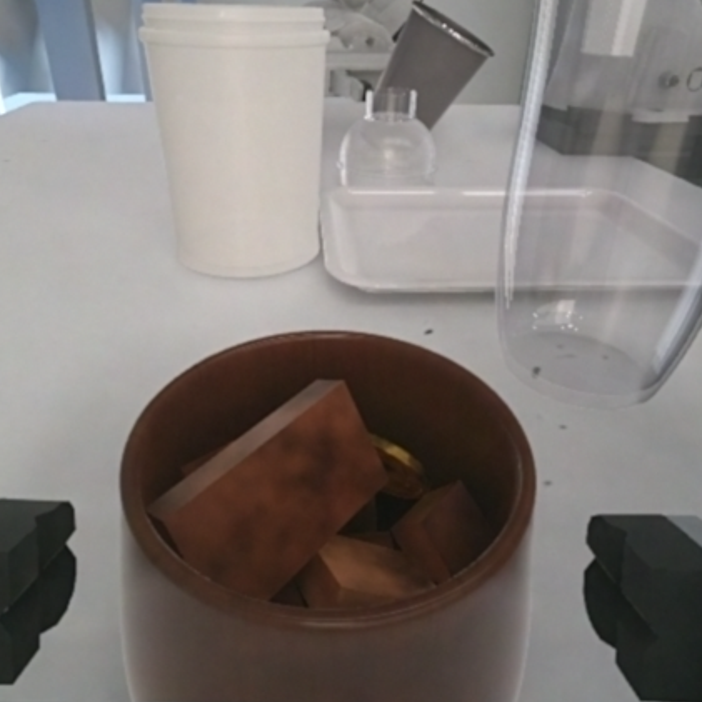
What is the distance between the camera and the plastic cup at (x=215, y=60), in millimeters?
254 mm
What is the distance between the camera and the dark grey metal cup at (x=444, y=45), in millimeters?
462 mm
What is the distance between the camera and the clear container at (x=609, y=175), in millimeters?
175 mm
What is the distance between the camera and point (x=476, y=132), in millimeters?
689 mm
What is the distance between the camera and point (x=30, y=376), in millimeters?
238 mm
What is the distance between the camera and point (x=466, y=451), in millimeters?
118 mm
